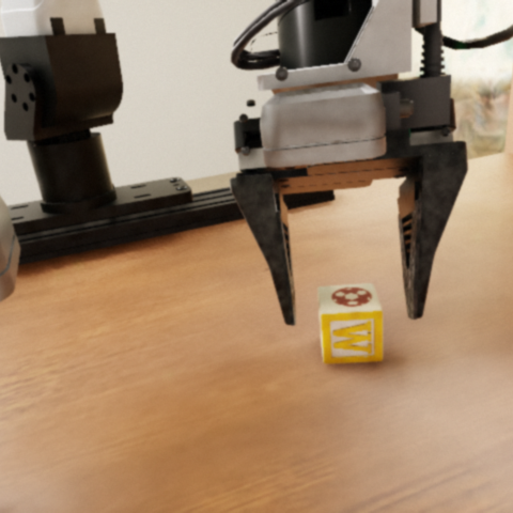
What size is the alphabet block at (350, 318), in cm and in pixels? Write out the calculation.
True span ≈ 4.1 cm
Edge pixels: (348, 284), (353, 362)
Apparent span = sqrt((353 - 348)^2 + (362 - 284)^2) = 78 px
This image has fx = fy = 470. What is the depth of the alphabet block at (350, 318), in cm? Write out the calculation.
Distance from the camera = focal length * true span / apparent span = 470 * 4.1 / 78 = 24.7 cm
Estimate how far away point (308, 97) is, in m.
0.15
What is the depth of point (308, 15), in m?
0.23
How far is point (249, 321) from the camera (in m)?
0.29
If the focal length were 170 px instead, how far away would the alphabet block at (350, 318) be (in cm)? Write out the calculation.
Distance from the camera = focal length * true span / apparent span = 170 * 4.1 / 78 = 8.9 cm
